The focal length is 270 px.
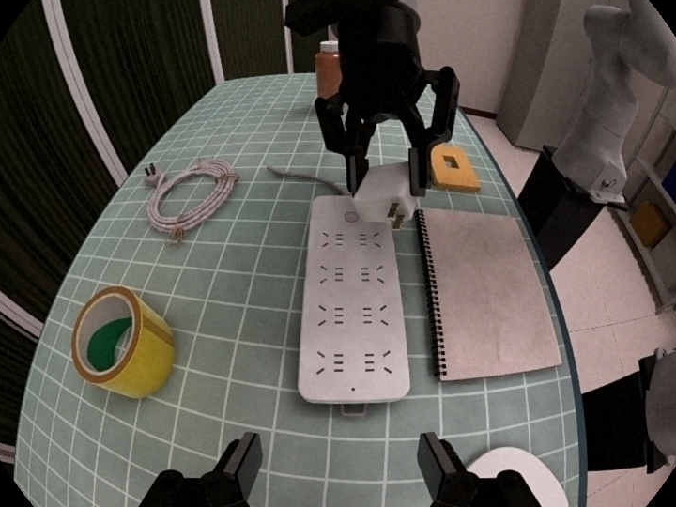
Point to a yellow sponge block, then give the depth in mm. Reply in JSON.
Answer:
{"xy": [452, 181], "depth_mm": 369}

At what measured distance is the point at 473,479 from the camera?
0.074 meters

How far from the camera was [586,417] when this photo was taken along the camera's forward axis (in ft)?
0.839

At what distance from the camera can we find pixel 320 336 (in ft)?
0.725

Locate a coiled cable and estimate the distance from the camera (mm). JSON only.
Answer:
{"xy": [161, 224], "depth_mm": 320}

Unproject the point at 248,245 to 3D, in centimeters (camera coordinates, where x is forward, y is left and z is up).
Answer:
(31.4, 10.6, 0.9)

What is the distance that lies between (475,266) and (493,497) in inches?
9.81

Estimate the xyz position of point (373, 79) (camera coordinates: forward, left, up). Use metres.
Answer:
(0.202, -0.030, 0.149)

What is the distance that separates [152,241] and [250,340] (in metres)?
0.212

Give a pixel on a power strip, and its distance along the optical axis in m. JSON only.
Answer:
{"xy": [366, 330], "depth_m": 0.224}

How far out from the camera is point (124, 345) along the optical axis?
0.760ft

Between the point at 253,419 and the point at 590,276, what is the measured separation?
1.750 metres

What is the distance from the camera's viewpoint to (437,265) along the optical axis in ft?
0.928

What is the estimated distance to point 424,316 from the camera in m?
0.259

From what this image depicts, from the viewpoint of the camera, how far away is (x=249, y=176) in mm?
395

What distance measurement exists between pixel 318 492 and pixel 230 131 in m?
0.584

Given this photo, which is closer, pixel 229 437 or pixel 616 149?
pixel 229 437

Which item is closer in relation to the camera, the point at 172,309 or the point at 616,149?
the point at 172,309

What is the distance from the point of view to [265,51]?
108.9 centimetres

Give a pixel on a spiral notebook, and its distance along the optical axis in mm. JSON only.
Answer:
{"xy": [484, 313], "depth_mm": 247}

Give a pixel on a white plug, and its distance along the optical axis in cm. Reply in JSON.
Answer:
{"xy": [378, 187], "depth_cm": 21.0}

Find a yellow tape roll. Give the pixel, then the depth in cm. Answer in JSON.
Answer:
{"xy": [95, 323], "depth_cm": 19.9}

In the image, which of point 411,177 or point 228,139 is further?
point 228,139
